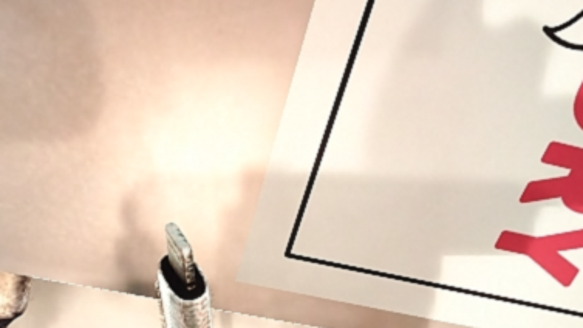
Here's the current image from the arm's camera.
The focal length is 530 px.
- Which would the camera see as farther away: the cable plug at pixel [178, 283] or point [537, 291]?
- point [537, 291]
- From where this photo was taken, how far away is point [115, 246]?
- approximately 8.8 cm
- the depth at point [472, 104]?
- approximately 8.2 cm
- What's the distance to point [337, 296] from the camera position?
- approximately 9.5 cm
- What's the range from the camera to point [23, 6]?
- approximately 7.1 cm
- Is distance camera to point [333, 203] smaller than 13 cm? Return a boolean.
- true
